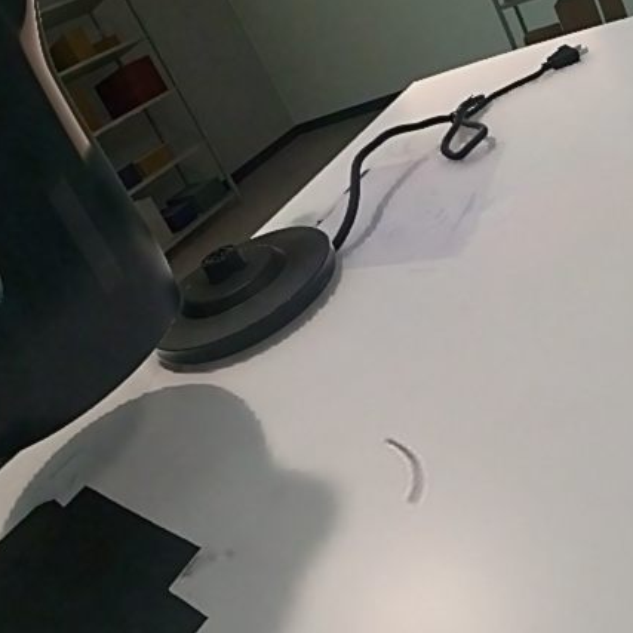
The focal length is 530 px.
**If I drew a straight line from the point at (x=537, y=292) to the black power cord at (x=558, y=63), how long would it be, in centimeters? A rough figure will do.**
38 cm

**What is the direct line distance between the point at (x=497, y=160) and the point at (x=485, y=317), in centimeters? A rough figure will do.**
19 cm

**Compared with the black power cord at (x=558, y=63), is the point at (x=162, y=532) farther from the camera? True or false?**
false

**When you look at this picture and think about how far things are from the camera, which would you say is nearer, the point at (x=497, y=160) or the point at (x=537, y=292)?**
the point at (x=537, y=292)

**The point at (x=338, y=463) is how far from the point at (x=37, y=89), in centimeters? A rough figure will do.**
19 cm

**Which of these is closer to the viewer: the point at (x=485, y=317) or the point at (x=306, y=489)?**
the point at (x=306, y=489)

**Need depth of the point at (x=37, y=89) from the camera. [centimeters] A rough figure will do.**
17 cm

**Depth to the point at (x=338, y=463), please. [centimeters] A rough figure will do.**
21 cm

